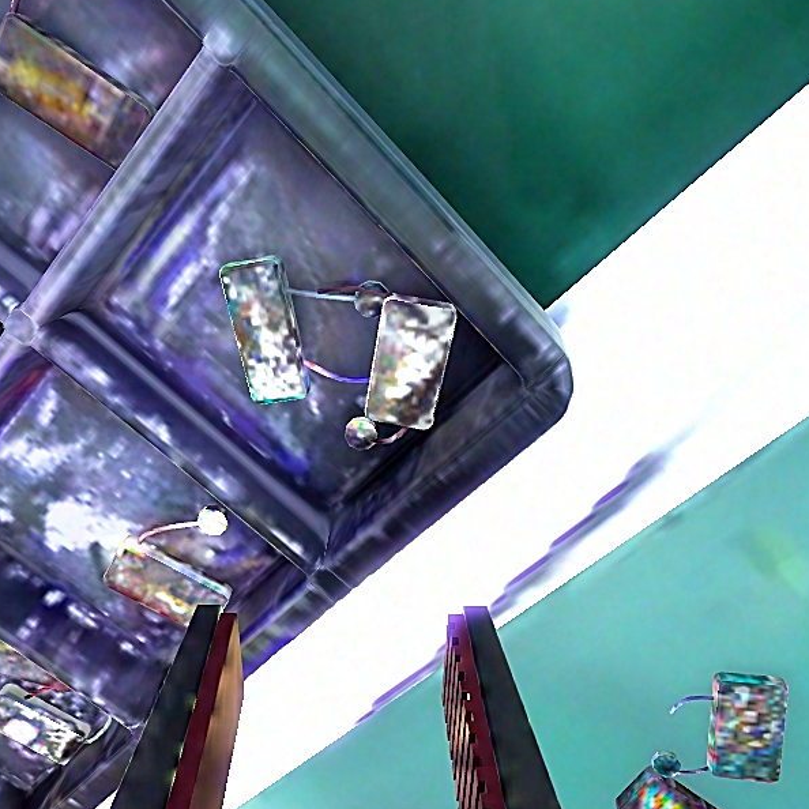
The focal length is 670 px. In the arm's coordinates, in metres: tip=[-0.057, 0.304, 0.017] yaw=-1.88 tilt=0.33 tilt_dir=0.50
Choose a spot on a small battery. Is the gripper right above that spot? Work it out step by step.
Small battery: at (407, 391)
Going straight down, the gripper lands at: (402, 537)
Error right in the picture ≈ 0.007 m
Error up in the picture ≈ 0.048 m
Picture right, in the arm's axes = (cos(yaw), sin(yaw)) = (cos(-1.88), sin(-1.88)) = (-0.304, -0.953)
Picture up, in the arm's axes = (-sin(yaw), cos(yaw)) = (0.953, -0.304)
Move = error right × picture right + error up × picture up = 0.007 × (-0.304, -0.953) + 0.048 × (0.953, -0.304) = (0.044, -0.021) m
Target = tip + move = (-0.057, 0.304) + (0.044, -0.021) = (-0.013, 0.283) m
Length of the move = √(0.044² + (-0.021)²) = 0.049 m
Lined up (within 0.02 m)? 0.049 ≥ 0.02, so no
